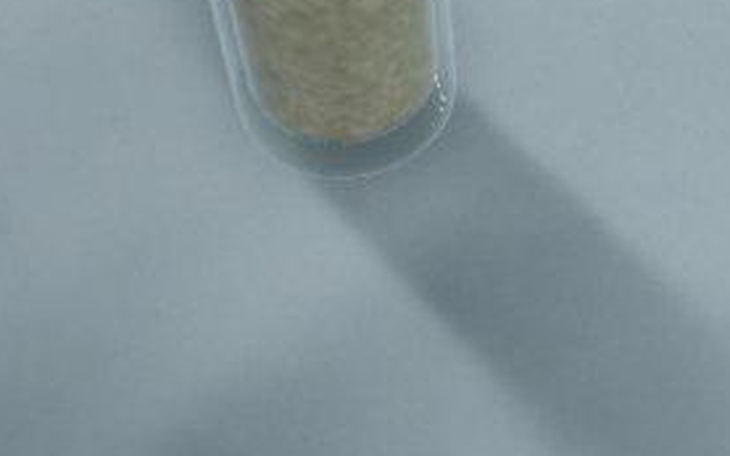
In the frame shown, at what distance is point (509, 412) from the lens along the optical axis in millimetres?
283

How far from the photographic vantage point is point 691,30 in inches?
12.66

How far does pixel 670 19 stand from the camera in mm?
323

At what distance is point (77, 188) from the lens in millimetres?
315

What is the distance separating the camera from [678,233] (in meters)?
0.298

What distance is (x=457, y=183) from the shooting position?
308 millimetres

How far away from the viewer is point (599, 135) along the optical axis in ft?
1.019

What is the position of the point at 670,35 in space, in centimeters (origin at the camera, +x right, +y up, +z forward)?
(5.5, 3.5, 32.1)

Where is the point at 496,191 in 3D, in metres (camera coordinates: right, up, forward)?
(0.022, 0.006, 0.306)

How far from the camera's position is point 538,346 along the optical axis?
28.9 centimetres

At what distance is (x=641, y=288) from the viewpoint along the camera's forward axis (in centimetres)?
29.3

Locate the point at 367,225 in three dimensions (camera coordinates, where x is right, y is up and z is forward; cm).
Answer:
(0.1, 0.0, 30.5)
